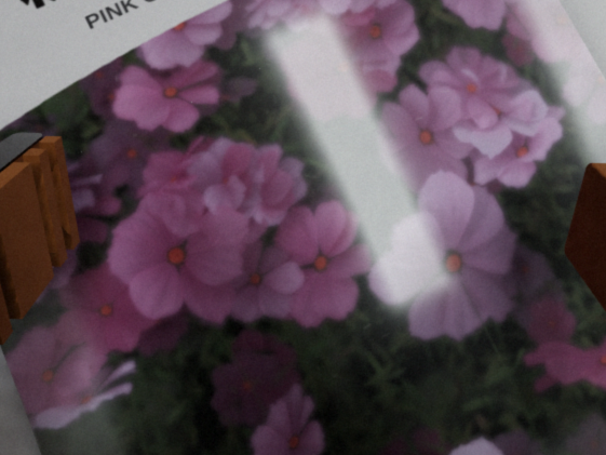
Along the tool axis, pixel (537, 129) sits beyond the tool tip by 21mm.
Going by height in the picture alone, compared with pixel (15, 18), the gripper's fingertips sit lower.
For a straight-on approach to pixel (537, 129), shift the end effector 36mm right and 2mm up.
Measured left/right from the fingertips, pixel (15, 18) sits 54mm left.
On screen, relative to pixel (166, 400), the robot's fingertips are higher.
